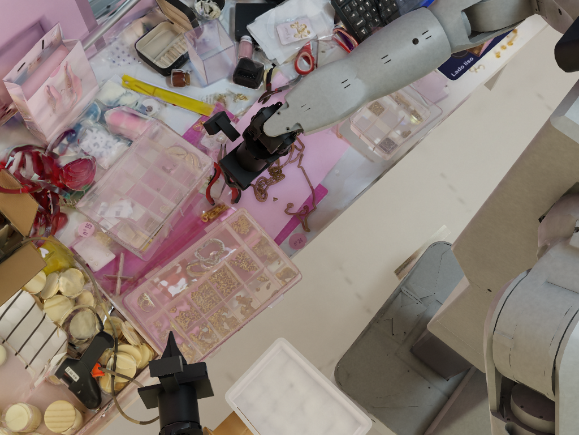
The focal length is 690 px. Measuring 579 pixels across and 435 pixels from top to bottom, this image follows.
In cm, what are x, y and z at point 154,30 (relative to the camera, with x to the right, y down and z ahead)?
(-29.4, -40.5, 150.3)

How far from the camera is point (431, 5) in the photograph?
1.14 metres

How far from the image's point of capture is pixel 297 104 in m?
1.12

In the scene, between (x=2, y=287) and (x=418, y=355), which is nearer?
(x=2, y=287)

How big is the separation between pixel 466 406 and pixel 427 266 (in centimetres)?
41.3

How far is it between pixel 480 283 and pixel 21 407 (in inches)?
31.62

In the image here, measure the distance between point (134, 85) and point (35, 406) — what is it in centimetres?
67.6

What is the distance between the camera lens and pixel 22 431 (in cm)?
120.4

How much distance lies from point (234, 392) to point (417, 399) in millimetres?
470

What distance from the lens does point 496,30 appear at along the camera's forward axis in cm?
114.2

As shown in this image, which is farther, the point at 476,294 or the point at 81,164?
the point at 81,164

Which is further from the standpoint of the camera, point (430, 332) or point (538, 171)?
point (430, 332)

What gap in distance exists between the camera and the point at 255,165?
123.6 cm

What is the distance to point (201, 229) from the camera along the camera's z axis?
1374mm

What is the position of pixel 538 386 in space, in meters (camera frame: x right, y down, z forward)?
(0.241, 0.163, 0.670)

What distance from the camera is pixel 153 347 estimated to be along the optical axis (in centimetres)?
126.4

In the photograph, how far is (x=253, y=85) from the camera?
1.47 meters
